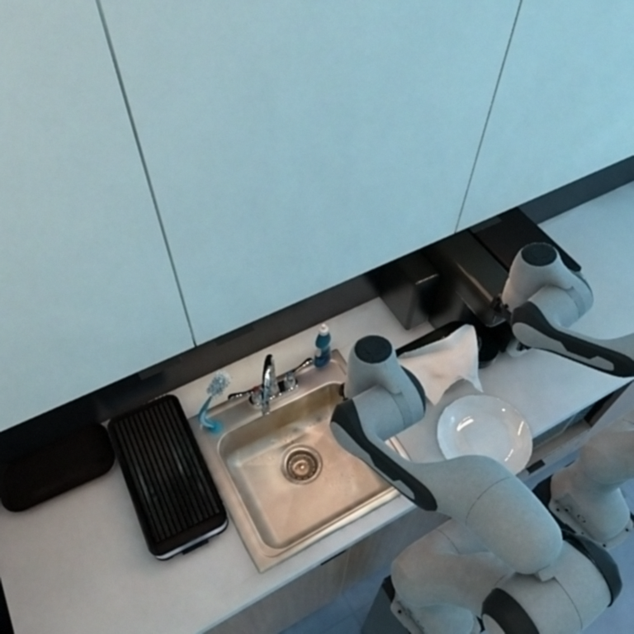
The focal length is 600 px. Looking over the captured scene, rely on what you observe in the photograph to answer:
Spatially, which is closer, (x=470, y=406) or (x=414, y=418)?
(x=414, y=418)

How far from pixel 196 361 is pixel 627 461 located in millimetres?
1101

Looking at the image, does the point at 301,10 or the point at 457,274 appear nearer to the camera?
the point at 301,10

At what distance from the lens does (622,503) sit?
1.507 m

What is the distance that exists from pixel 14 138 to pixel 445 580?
0.978 meters

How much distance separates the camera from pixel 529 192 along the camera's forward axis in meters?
1.261

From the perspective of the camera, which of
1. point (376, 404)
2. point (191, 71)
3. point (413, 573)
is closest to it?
point (191, 71)

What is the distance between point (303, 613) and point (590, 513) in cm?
103.0

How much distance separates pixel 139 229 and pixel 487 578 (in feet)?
2.622

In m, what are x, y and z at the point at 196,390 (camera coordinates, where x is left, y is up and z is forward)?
(0.353, -0.213, 1.750)

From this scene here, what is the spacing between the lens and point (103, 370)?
3.215ft

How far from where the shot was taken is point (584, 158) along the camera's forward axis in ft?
4.173

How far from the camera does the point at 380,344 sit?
109.2 centimetres

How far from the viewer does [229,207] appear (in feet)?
2.800

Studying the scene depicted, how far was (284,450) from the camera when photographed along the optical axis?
178.8cm

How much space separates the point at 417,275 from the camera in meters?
1.699

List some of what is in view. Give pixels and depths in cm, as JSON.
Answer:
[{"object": "bottle brush", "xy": [224, 379], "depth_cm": 150.3}, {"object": "black rounded slab", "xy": [44, 472], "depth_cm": 159.6}, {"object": "white sheet", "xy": [428, 359], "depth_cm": 156.2}, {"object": "black water tank", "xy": [416, 290], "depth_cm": 170.4}, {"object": "blue dish soap bottle", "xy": [322, 352], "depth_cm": 172.4}]

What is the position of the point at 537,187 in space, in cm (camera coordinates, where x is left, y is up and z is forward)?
(-46.5, 27.2, 126.3)
